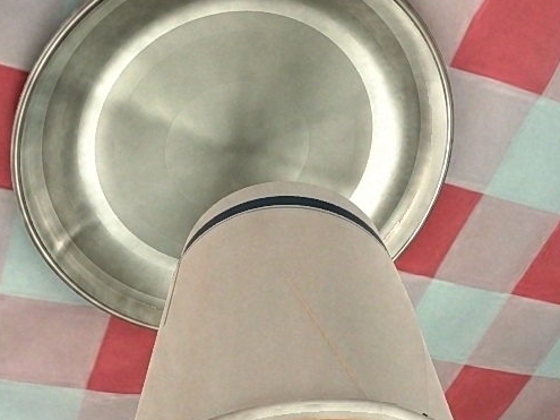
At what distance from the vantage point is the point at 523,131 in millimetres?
264

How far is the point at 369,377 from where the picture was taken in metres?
0.104

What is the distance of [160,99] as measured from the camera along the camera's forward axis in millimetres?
223

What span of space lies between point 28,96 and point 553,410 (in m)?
0.293

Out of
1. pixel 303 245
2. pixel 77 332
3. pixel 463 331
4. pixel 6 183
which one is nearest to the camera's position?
pixel 303 245

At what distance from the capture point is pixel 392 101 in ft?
0.789

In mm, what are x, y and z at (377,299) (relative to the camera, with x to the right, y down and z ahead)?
(18, 16, 130)

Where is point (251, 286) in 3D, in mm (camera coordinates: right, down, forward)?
(-5, 14, 128)

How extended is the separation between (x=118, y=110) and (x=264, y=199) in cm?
7.9

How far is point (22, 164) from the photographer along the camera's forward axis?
0.690ft

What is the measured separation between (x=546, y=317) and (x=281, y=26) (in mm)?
186

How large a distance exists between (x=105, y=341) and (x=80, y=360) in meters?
0.013

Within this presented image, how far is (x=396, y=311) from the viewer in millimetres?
131

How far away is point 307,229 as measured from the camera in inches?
5.82

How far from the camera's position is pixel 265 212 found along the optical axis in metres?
0.156

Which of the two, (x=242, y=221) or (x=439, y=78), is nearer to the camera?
(x=242, y=221)

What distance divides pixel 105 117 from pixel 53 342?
0.307 feet

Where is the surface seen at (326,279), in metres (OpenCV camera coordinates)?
(0.008, 0.012, 0.129)

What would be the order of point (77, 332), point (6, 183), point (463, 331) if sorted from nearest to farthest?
point (6, 183) → point (77, 332) → point (463, 331)

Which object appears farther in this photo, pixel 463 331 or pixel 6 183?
pixel 463 331

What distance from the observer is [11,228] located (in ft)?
0.772

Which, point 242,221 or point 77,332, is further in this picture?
point 77,332

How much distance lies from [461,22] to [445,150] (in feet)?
0.133
